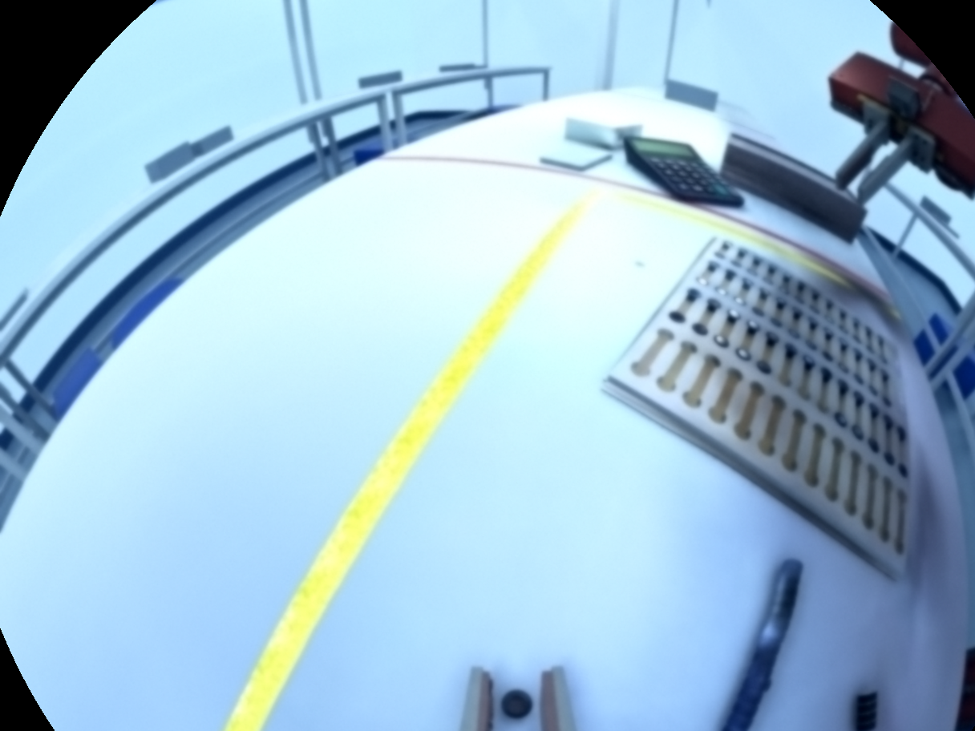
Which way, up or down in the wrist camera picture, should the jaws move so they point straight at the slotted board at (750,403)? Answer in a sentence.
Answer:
In the gripper's camera frame, the direction toward the slotted board at (750,403) is up.
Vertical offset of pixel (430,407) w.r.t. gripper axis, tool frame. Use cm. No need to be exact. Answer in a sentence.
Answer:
To line the gripper up with pixel (430,407) in its own frame, it must move 7 centimeters up.
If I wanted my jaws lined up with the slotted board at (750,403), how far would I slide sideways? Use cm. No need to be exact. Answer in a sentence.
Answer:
Seen from the wrist camera, the slotted board at (750,403) is offset from the fingertips by 13 centimeters to the right.
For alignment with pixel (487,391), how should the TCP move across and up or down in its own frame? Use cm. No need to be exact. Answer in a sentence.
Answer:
The in-plane displacement from the gripper axis to pixel (487,391) amounts to 1 centimeter to the left and 8 centimeters up.
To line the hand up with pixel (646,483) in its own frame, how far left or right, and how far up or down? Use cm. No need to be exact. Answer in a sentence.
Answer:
In the end effector's frame, pointing the fingers straight at pixel (646,483) calls for a shift of 6 centimeters to the right and 5 centimeters up.
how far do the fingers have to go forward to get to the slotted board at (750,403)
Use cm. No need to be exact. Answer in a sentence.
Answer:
The remaining forward travel before the fingers are even with the slotted board at (750,403) is 10 centimeters.
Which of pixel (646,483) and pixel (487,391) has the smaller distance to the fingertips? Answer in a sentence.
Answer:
Of the two candidates, pixel (646,483) and pixel (487,391), the one nearest the TCP is pixel (646,483).
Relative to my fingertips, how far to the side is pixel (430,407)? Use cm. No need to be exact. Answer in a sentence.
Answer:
Centering the tool tip on pixel (430,407) calls for a sideways translation of 4 centimeters to the left.
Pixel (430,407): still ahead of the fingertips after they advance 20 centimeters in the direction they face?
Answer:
no
